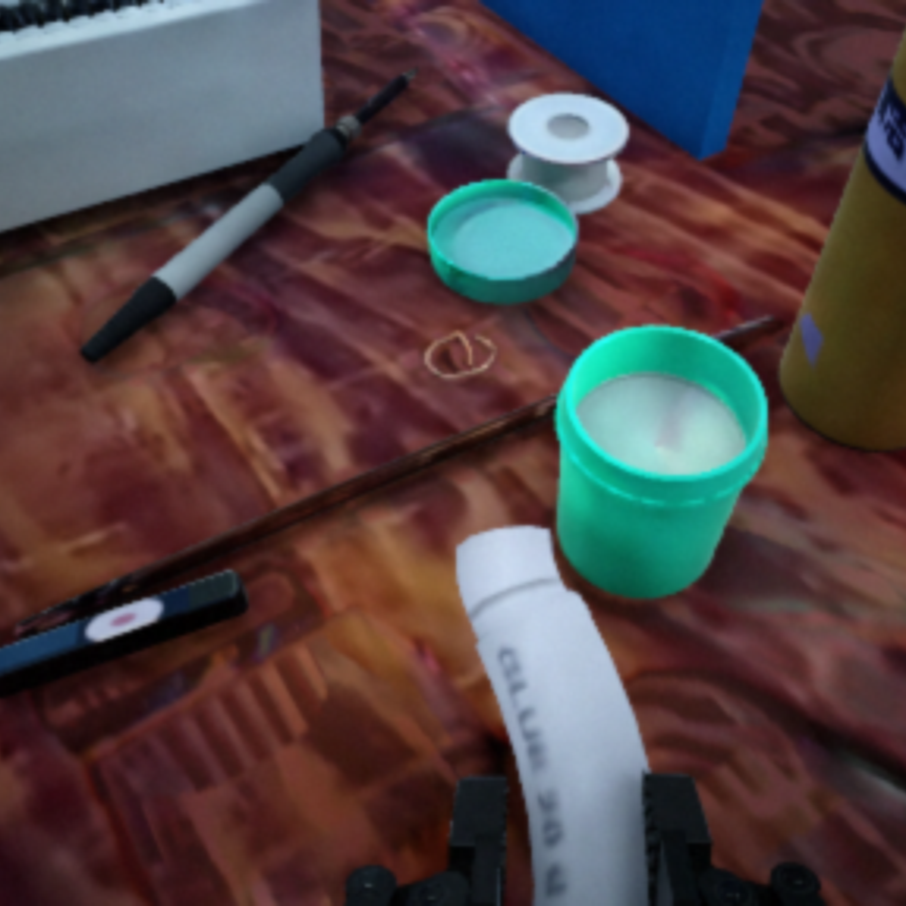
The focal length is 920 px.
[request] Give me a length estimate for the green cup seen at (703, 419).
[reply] 3.5 inches
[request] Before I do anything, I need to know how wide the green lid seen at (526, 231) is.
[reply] 2.6 inches
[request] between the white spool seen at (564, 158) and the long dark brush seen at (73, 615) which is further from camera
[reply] the white spool
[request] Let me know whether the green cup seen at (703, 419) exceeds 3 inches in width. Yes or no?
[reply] no
